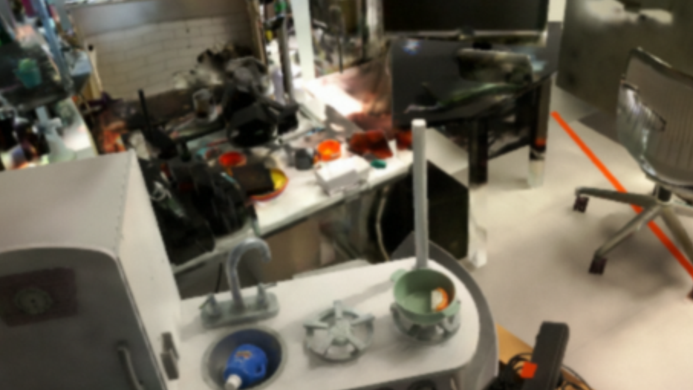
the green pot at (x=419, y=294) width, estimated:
0.12 metres
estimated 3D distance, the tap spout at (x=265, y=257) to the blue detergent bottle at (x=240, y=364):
0.21 metres
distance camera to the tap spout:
1.34 metres
